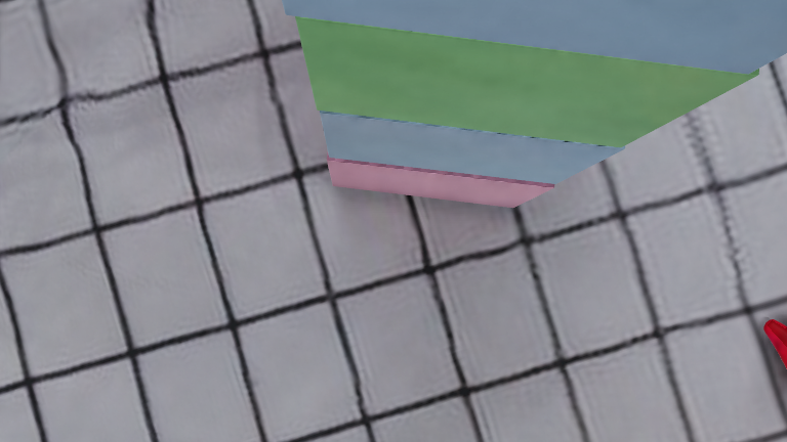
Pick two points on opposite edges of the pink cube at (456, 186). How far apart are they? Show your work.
Real span ≈ 7.0 cm
Endpoints: (329, 169), (533, 197)
Span in pixels = √((533 − 329)² + (197 − 169)²) = 206 px
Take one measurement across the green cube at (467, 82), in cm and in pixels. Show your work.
Real span ≈ 7.0 cm
Endpoints: (306, 64), (694, 108)
Span in pixels = √((694 − 306)² + (108 − 64)²) = 390 px
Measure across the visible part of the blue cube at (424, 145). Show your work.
Real span ≈ 7.0 cm
Endpoints: (323, 133), (591, 165)
Span in pixels = √((591 − 323)² + (165 − 133)²) = 270 px
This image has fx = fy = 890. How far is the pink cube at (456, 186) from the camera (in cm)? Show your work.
Distance = focal length × real span / span in pixels = 890 × 7.0 / 206 = 30.2 cm
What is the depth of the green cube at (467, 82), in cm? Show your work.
Distance = focal length × real span / span in pixels = 890 × 7.0 / 390 = 16.0 cm
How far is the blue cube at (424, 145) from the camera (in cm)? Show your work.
Distance = focal length × real span / span in pixels = 890 × 7.0 / 270 = 23.1 cm
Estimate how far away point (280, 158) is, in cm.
34.2
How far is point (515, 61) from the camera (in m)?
0.142
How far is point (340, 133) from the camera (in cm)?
22.6
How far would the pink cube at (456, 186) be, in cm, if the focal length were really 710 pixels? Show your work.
Distance = focal length × real span / span in pixels = 710 × 7.0 / 206 = 24.1 cm
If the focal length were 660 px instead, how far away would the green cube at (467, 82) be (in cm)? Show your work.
Distance = focal length × real span / span in pixels = 660 × 7.0 / 390 = 11.8 cm
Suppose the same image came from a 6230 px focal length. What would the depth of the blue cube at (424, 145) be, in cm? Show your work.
Distance = focal length × real span / span in pixels = 6230 × 7.0 / 270 = 161.5 cm
